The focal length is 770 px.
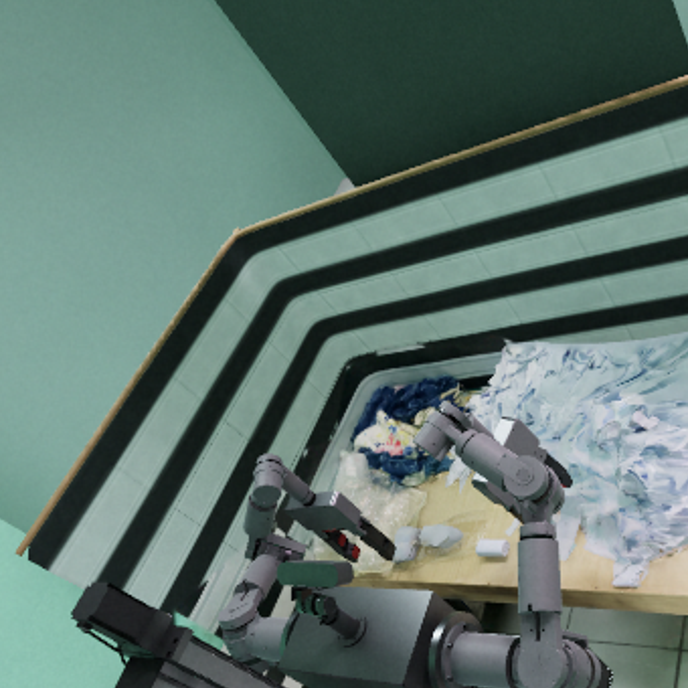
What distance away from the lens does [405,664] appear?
4.299ft

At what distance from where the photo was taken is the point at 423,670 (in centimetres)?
133.4

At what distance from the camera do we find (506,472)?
1.286m

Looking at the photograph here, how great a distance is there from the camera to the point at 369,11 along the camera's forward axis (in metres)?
1.730

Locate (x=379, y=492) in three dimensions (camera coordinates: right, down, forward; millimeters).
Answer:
(107, 468, 2379)

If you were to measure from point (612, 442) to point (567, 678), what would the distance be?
2.504 feet

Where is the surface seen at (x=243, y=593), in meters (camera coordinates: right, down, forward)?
(-0.236, 0.593, 1.825)

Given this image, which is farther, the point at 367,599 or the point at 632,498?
the point at 632,498

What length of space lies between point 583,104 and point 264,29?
0.745m

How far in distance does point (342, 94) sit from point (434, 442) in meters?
0.901

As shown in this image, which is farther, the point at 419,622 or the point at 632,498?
the point at 632,498

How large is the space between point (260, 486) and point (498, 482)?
651 millimetres

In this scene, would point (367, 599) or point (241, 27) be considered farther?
point (241, 27)

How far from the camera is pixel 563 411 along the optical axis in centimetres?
197.6

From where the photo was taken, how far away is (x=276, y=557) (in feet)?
6.521

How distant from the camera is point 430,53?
1.740 m

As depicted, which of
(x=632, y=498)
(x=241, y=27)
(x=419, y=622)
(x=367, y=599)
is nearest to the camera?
(x=419, y=622)

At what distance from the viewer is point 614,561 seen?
1747 millimetres

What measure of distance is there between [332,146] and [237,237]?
47.4 centimetres

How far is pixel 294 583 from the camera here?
140.2 centimetres

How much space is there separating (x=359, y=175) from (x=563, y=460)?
924 mm

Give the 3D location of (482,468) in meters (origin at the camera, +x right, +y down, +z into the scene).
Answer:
(0.261, 0.238, 1.429)

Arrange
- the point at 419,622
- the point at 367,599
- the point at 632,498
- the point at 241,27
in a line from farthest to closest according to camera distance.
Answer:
the point at 241,27 → the point at 632,498 → the point at 367,599 → the point at 419,622
